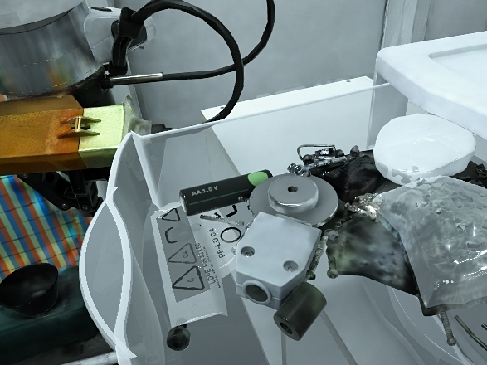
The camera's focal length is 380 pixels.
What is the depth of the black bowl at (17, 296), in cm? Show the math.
True size ≈ 13.9 cm
Edge pixels: (26, 265), (26, 316)
Apparent size = 316 − 265 = 51 px
Distance from the camera = focal length × true size ÷ apparent size = 380 × 13.9 ÷ 51 = 103.6 cm
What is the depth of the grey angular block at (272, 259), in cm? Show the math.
True size ≈ 3.3 cm
Edge pixels: (235, 245), (315, 275)
Apparent size = √((315 − 235)² + (275 − 245)²) = 85 px
Distance from the camera = focal length × true size ÷ apparent size = 380 × 3.3 ÷ 85 = 14.8 cm
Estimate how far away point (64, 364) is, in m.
1.049
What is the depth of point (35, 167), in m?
0.247
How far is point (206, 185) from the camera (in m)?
0.195
